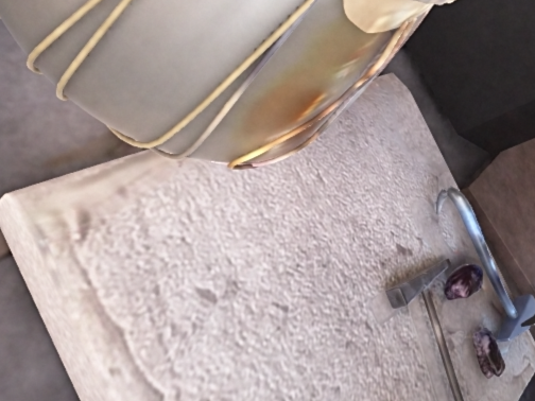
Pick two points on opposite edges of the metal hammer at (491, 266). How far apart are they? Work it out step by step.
Real size ≈ 19.9 cm
Opposite edges: (453, 186), (522, 332)
Size in the image = √((522 − 453)² + (332 − 186)²) = 161 px
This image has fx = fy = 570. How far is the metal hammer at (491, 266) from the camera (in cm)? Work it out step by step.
Distance from the camera = focal length × real size / size in the image = 570 × 19.9 / 161 = 70.5 cm
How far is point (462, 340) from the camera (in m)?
0.650
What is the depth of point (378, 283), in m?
0.594
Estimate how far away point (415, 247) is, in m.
0.652
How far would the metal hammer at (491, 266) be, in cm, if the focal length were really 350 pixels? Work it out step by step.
Distance from the camera = focal length × real size / size in the image = 350 × 19.9 / 161 = 43.3 cm
